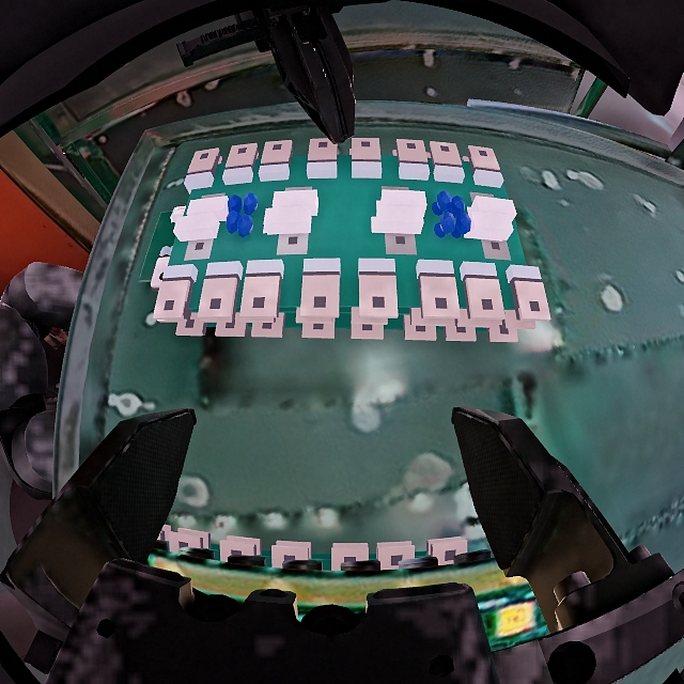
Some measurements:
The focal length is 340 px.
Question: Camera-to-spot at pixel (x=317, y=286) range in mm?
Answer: 129 mm.

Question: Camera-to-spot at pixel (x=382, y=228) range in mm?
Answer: 140 mm.

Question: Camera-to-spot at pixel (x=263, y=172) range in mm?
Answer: 151 mm.

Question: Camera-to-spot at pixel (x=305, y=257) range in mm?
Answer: 141 mm.

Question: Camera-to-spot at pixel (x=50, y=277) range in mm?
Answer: 347 mm.

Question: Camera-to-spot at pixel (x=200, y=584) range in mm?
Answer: 101 mm.

